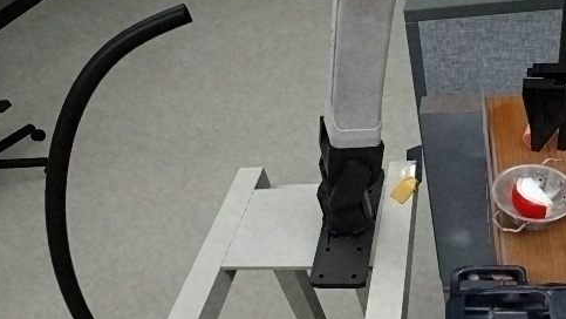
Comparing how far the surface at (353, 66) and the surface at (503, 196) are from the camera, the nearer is the surface at (353, 66).
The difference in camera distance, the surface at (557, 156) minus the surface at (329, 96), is 103 mm.
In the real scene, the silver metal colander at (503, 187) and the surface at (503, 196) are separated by 12 mm, point to point.
